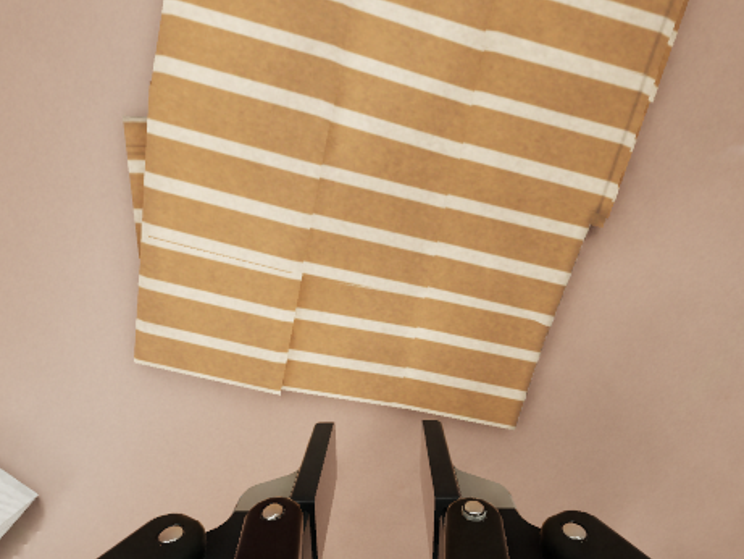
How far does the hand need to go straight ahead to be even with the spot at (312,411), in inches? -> That'd be 5.1in.
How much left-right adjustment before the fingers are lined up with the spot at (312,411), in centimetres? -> Estimate: 4.7cm to the left.
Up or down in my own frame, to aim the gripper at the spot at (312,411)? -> Shift down.
